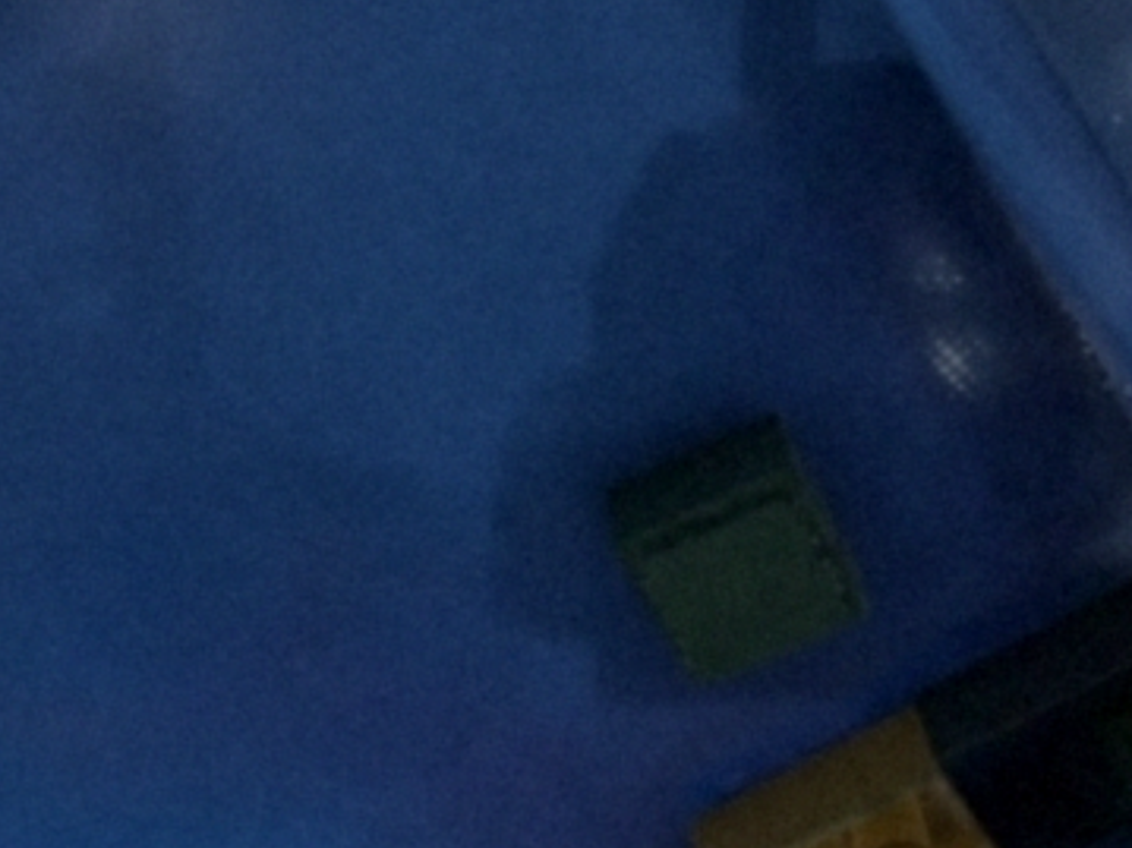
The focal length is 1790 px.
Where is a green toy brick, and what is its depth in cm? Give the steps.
Pixel: (755, 515)
Edges: (687, 451), (781, 655)
Apparent size = sqrt((781 - 687)**2 + (655 - 451)**2) = 225 px
True size ~ 1.8 cm
Distance from the camera = focal length * true size / apparent size = 1790 * 1.8 / 225 = 14.3 cm
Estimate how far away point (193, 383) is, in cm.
14.8
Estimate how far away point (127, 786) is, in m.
0.165
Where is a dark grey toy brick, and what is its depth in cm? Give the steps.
Pixel: (1054, 805)
Edges: (1032, 634), (1131, 825)
Apparent size = sqrt((1131 - 1032)**2 + (825 - 634)**2) = 215 px
True size ~ 1.8 cm
Distance from the camera = focal length * true size / apparent size = 1790 * 1.8 / 215 = 15.0 cm
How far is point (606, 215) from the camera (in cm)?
14.2
